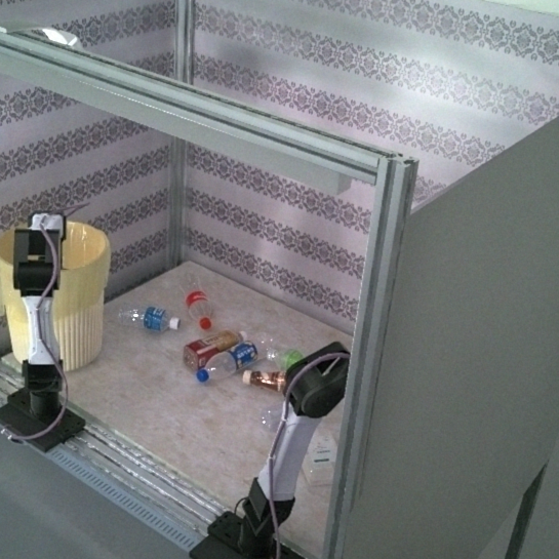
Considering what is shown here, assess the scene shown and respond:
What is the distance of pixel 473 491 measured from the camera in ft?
5.217

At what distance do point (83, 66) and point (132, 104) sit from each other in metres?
0.083

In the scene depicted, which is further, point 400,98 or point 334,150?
point 400,98

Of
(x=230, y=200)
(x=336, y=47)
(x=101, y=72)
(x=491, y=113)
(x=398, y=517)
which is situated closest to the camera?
(x=101, y=72)

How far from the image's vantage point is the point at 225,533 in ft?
5.645

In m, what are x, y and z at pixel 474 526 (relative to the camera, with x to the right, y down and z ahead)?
(0.378, 0.479, 1.708)

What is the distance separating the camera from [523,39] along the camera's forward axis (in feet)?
6.008

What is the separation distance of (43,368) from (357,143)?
122.6cm

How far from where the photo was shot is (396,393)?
1.077 metres

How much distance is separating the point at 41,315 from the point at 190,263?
2.893 ft

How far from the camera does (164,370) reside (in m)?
2.195

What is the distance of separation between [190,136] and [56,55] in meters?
0.222

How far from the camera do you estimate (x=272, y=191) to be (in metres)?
2.400

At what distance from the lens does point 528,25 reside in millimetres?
1814

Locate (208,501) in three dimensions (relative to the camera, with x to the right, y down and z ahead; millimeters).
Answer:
(-150, 470, 1861)

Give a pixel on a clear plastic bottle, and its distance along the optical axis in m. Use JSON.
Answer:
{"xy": [148, 316], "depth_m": 2.302}

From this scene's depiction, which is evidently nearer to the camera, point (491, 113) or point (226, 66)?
point (491, 113)

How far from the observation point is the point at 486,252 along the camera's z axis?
3.832ft
